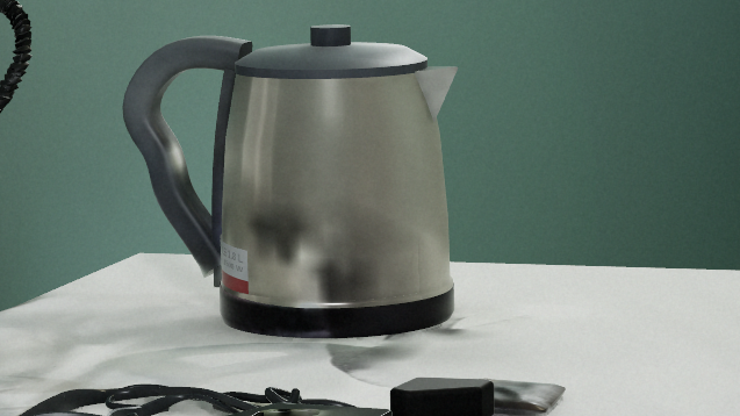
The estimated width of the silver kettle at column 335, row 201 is 0.22 meters.
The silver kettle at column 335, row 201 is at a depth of 1.56 meters.
